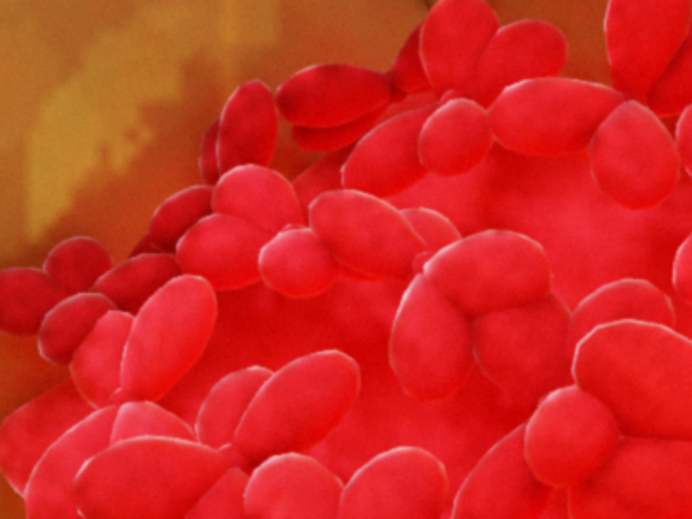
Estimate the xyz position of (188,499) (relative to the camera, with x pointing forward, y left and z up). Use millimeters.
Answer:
(481, 50, -76)

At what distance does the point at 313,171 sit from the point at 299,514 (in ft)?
0.94

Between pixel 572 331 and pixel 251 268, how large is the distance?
15.9 cm

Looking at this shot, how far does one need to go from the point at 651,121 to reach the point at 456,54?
109 millimetres

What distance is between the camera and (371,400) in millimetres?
580

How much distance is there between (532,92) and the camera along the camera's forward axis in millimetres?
535

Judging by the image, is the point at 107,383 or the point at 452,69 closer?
the point at 107,383

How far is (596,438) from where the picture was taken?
415 mm

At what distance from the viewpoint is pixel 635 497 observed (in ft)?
1.36

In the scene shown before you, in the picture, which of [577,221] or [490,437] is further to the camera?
[577,221]

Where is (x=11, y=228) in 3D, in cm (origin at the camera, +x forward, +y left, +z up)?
(67.9, 15.0, 1.4)

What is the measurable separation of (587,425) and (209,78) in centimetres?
34.8

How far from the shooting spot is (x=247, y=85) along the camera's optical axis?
653 mm

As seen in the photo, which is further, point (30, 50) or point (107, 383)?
point (30, 50)

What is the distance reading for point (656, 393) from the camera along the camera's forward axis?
0.41 m

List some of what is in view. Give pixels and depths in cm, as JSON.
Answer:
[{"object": "red petaled decoration", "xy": [475, 37], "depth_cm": 61.5}]

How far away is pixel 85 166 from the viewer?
689 millimetres

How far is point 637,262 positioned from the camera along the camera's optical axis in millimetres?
572
